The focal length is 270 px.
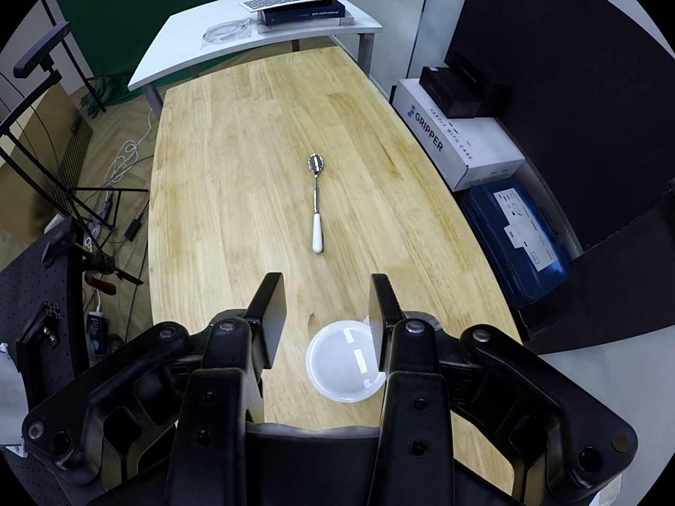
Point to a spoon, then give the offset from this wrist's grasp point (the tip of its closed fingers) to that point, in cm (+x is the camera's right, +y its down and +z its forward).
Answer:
[315, 161], offset (-3.2, -17.1, 31.7)

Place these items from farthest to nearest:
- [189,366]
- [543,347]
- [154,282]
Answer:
[543,347]
[154,282]
[189,366]

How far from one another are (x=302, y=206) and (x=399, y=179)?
6.58 inches

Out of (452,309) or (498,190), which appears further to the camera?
(498,190)

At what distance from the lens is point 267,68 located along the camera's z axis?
57.2cm

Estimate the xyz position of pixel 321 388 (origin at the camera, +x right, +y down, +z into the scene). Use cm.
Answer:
(-1.2, 10.6, 19.3)

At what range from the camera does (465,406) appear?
0.065 m

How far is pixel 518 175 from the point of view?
0.792m

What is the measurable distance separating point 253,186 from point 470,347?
16.48 inches

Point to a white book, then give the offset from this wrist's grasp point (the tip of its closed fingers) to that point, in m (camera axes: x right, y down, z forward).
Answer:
(329,21), offset (-0.021, -0.727, 0.500)

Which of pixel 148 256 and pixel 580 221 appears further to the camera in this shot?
pixel 580 221

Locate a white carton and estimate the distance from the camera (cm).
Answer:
[469,160], 63.7 cm

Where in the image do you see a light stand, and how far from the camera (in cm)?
[69, 191], 74.9 cm

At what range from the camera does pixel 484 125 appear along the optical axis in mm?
708

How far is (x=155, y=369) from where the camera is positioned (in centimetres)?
6.5

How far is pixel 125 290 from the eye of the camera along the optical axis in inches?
39.52

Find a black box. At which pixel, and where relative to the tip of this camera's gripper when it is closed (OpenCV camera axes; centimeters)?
[469, 68], offset (42.1, -60.0, 52.4)

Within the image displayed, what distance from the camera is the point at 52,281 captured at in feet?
0.881

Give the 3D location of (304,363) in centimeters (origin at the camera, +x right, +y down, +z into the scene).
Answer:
(-4.1, 13.9, 31.8)

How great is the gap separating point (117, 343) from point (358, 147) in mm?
1259

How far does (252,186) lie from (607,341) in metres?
1.058

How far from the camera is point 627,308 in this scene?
43.2 cm
